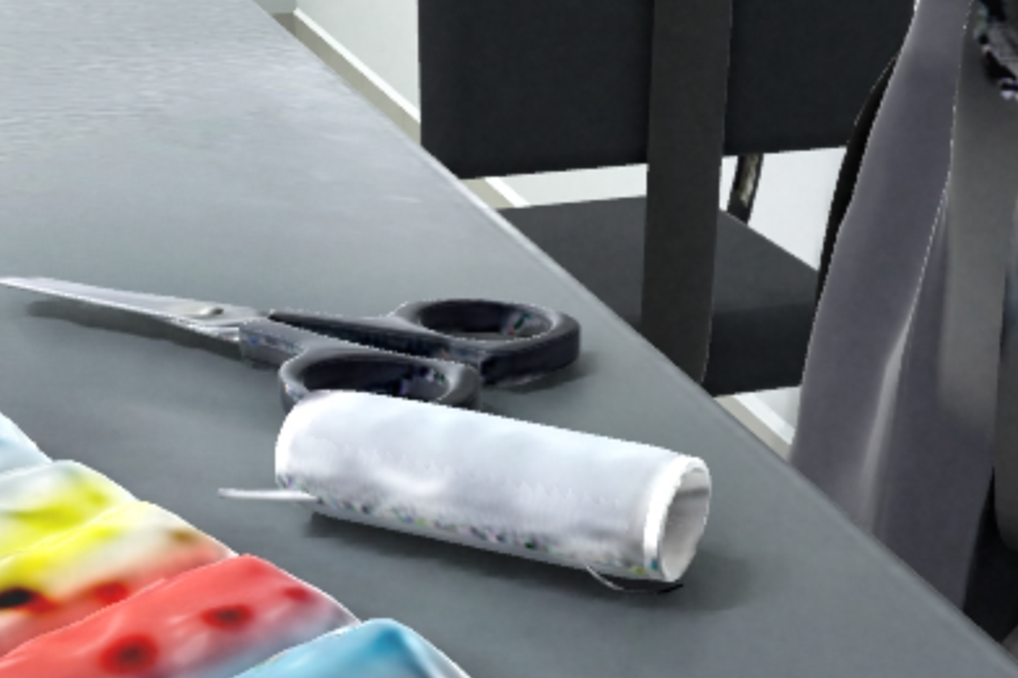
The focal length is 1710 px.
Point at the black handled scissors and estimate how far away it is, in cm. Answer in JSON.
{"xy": [372, 364], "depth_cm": 27.7}
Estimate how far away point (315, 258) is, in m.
0.352
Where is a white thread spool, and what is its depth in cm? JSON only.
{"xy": [450, 461], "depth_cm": 21.9}
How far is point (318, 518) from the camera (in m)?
0.238
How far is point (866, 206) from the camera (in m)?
0.584
